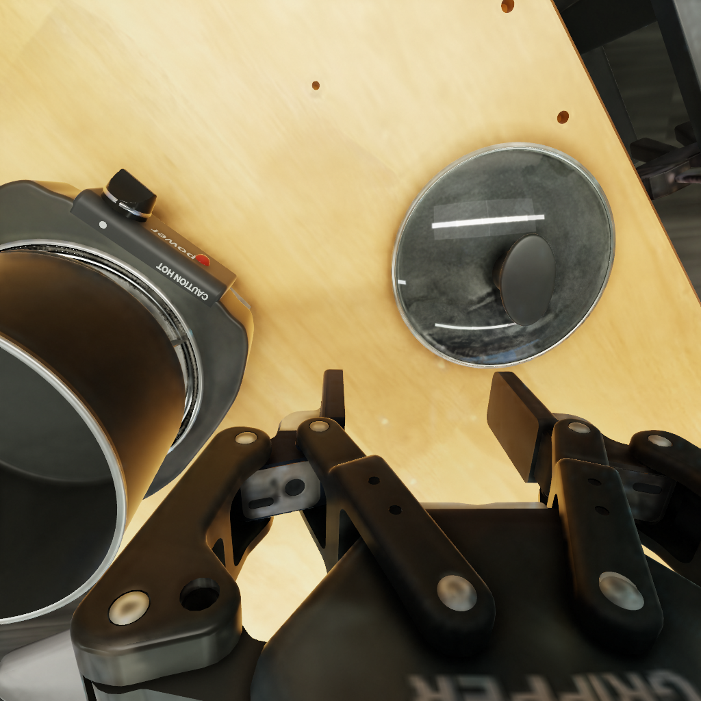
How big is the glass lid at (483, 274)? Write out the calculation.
Real size ≈ 16.8 cm
Edge pixels: (418, 340), (588, 170)
Size in the image = √((588 − 418)² + (340 − 170)²) = 240 px
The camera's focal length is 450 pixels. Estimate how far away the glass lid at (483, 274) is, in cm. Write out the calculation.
Depth = focal length × real size ÷ size in the image = 450 × 16.8 ÷ 240 = 31.5 cm
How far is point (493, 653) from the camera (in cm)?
6.5
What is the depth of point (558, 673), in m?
0.062
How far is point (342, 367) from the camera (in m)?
0.374
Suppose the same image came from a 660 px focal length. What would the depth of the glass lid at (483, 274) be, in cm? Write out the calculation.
Depth = focal length × real size ÷ size in the image = 660 × 16.8 ÷ 240 = 46.2 cm
